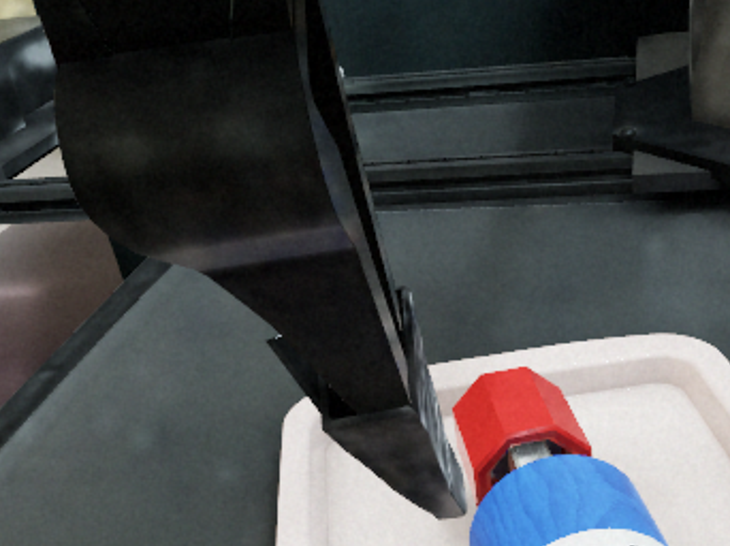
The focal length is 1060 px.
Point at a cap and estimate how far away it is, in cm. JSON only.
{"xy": [528, 402], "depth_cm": 28.5}
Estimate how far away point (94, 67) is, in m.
0.084
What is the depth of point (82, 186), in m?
0.081
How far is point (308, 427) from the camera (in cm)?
33.7
